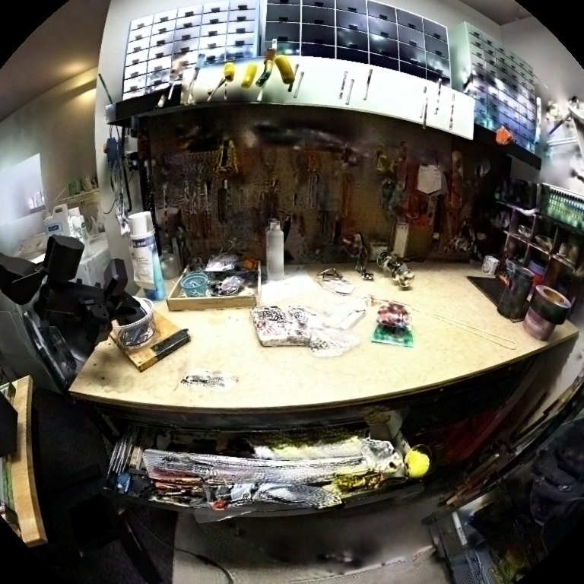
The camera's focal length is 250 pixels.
The point at [363, 230] and the tall white capped spray can located at [147, 265]: which is further from the camera?
Answer:
The point at [363, 230]
Tell me the distance from the viewpoint to the point at [281, 335].
Answer:
514 mm
How far into the scene is the speckled rectangular package located at [280, 333], counting from the camera?
Answer:
520 mm
How far off is the wooden board located at [175, 335] from whoever took this picture?
Answer:
509 mm
Estimate how far the wooden board located at [175, 335] lies from the point at [379, 351] in the physical scene.
Answer:
443 mm
